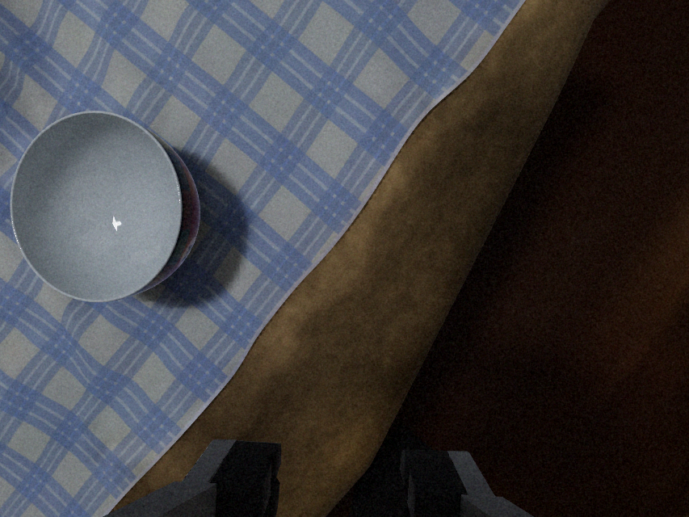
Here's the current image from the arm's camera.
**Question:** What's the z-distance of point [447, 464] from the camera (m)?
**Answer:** Close to 0.073 metres.

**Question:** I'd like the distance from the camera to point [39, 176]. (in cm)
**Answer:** Roughly 24.2 centimetres.

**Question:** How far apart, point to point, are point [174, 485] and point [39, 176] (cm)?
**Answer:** Approximately 26.2 centimetres.

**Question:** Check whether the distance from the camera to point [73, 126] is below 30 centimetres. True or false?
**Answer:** True.

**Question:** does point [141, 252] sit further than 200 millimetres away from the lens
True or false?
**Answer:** True.

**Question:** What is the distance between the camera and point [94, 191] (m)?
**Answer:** I'd estimate 0.264 metres.

